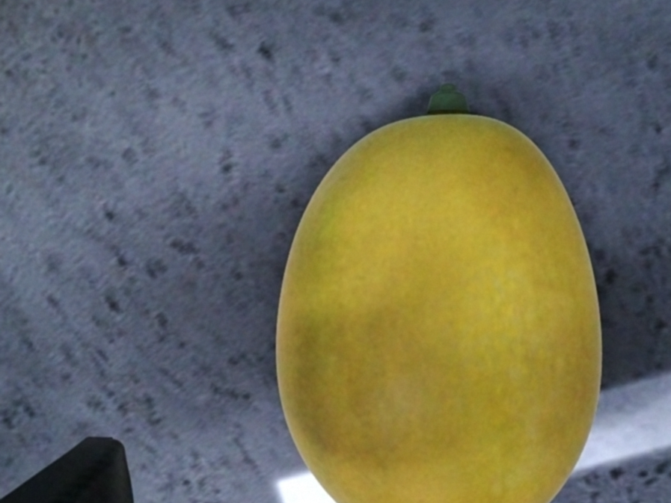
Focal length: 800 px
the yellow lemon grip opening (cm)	6.5
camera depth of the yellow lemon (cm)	13.2
